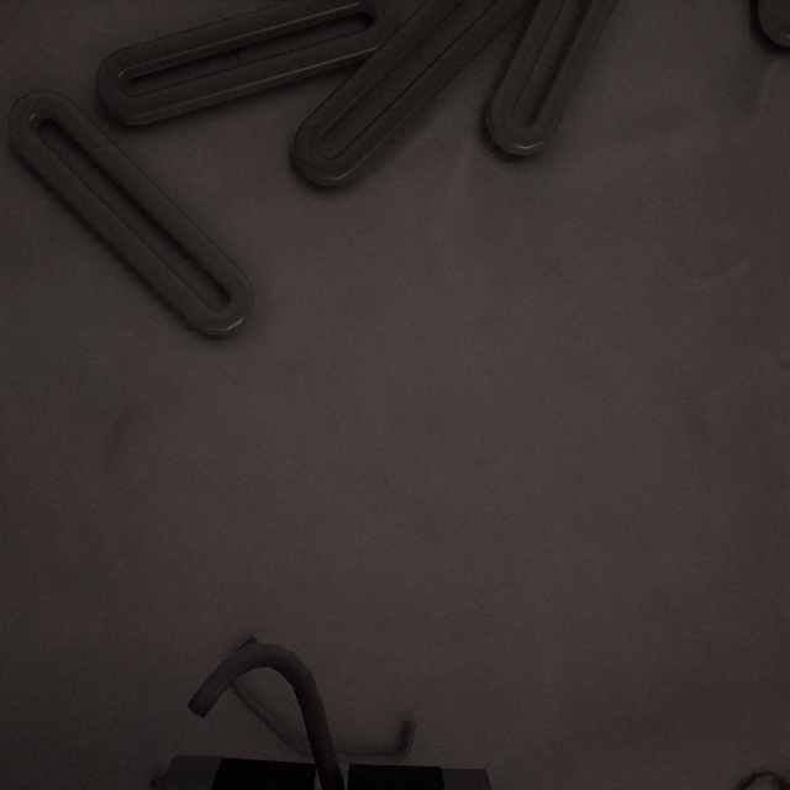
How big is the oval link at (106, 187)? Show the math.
Actual size: about 6.0 cm
Opposite edges: (17, 99), (245, 325)
Size in pixels = sqrt((245 - 17)^2 + (325 - 99)^2) = 321 px
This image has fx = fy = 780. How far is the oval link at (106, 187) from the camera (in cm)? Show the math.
Depth = focal length * actual size / size in pixels = 780 * 6.0 / 321 = 14.6 cm
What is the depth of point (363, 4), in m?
0.15
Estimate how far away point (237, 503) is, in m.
0.15
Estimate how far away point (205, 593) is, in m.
0.15
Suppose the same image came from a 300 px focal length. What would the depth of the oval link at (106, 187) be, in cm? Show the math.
Depth = focal length * actual size / size in pixels = 300 * 6.0 / 321 = 5.6 cm
